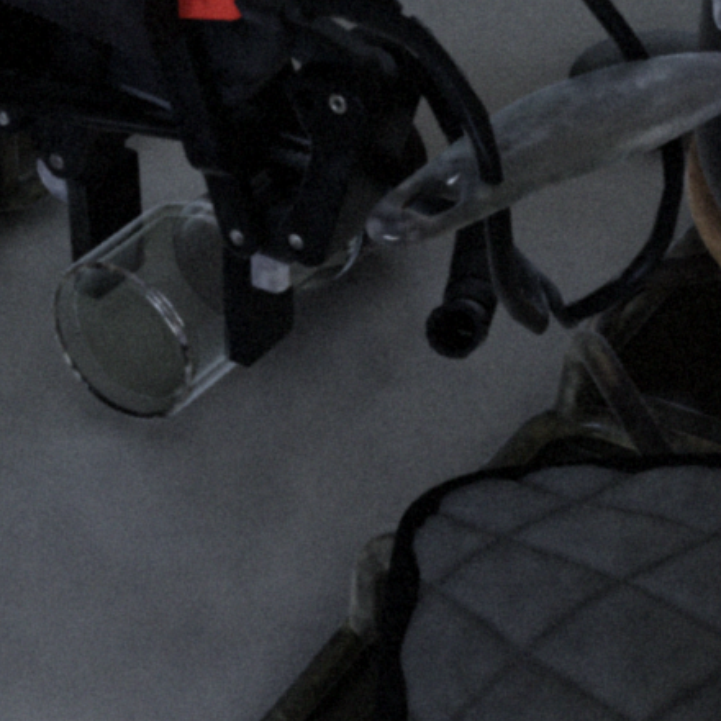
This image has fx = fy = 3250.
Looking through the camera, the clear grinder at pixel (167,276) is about 82.0 cm away.
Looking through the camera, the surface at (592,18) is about 102.6 cm away.
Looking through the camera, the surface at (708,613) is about 70.8 cm away.
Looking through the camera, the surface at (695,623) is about 70.6 cm away.
